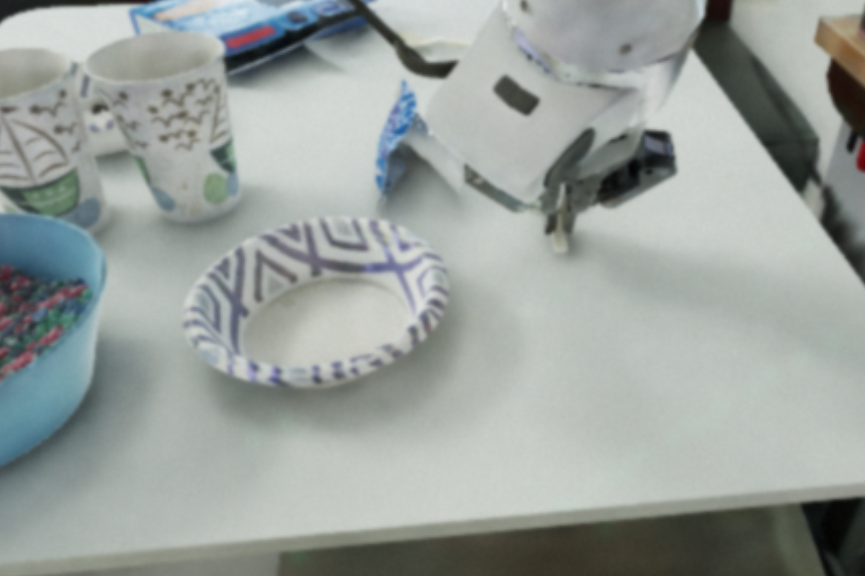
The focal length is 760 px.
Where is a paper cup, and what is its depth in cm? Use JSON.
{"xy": [150, 98], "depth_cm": 48.6}
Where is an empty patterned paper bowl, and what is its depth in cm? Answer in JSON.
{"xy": [285, 298], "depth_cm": 49.3}
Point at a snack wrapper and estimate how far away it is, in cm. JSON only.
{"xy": [417, 134], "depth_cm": 62.5}
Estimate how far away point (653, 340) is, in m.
0.46
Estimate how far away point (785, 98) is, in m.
1.29
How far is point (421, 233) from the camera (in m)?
0.55
